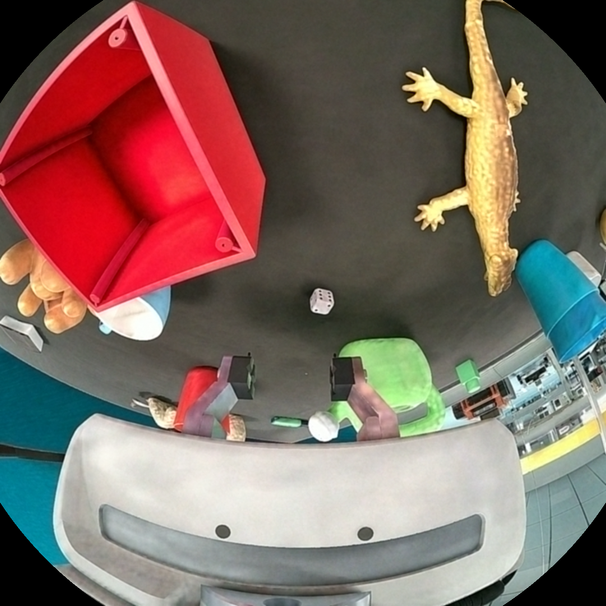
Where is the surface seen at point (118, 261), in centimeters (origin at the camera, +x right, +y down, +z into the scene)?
(-10.7, -2.4, 11.6)

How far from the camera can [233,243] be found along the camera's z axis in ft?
0.279

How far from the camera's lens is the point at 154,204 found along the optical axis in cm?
14.0

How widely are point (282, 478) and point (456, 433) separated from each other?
6.9cm

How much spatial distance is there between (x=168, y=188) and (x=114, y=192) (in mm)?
40

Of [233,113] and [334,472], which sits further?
[233,113]

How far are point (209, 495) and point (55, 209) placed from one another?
0.149 m

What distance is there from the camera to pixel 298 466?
0.238ft

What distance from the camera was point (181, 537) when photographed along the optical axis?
0.167 ft

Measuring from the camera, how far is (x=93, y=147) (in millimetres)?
98

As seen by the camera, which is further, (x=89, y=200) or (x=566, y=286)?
(x=566, y=286)

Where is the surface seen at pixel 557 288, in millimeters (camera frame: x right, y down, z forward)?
(226, -13, 139)

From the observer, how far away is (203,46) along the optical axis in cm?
6.4

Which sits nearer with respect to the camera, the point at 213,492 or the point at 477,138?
the point at 213,492

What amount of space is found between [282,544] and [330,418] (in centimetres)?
18.4

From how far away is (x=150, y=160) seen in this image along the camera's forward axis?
11.7 centimetres

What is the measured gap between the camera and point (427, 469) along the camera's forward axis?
0.224ft
